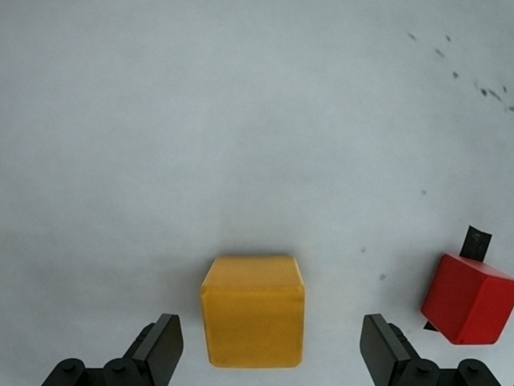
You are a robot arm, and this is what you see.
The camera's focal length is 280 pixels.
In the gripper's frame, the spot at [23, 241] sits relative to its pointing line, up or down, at 0.9 in up.
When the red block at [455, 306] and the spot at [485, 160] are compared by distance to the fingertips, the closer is the red block at [455, 306].
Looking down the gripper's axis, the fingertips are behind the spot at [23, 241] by 1.6 in.
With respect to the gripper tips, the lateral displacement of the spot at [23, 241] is 7.9 in to the left.
